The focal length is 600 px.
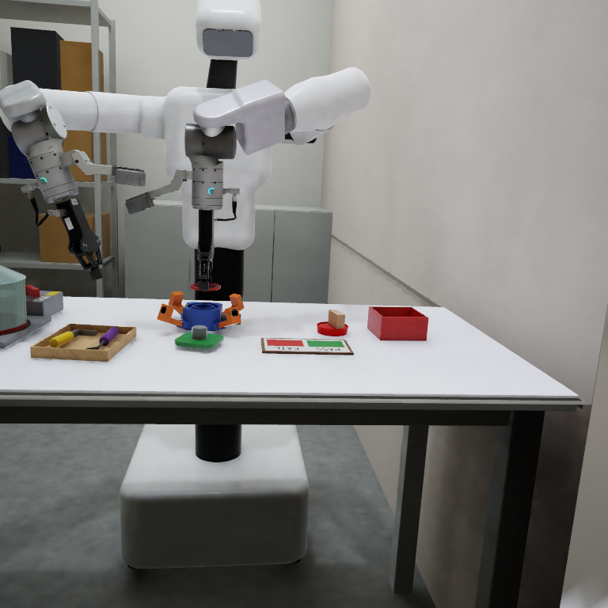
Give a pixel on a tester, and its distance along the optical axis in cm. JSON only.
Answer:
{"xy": [52, 300], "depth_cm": 117.1}

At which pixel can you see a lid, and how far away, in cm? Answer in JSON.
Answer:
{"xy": [191, 340], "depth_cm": 101.4}

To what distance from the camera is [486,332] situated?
1.243 m

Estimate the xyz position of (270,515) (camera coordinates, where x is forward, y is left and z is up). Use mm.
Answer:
(1501, 84, -529)

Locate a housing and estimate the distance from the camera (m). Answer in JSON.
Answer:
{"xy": [217, 321], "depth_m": 1.134}

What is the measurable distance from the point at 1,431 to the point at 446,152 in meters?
1.959

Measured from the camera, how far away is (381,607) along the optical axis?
1.488 m

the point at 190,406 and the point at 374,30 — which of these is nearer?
the point at 190,406

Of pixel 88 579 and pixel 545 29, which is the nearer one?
pixel 545 29

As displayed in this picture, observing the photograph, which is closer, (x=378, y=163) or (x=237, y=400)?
(x=237, y=400)

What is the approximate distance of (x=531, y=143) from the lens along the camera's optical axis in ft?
3.521

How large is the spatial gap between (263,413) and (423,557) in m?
0.971

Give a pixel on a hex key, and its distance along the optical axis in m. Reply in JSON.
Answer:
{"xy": [77, 332], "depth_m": 1.029}

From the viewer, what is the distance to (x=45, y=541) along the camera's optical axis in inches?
66.04

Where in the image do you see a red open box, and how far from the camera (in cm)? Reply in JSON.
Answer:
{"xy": [410, 322], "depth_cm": 112.7}

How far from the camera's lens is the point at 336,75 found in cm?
119.2

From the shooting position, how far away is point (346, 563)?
1.653 m

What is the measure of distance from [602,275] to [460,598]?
2.812ft

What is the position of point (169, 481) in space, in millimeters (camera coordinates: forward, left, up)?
(1522, 340, -451)

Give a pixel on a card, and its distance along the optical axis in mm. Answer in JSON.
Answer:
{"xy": [336, 347], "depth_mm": 1049}

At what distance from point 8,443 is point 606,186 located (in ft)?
7.179

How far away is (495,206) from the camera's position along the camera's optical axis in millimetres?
1218

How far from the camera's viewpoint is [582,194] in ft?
2.988
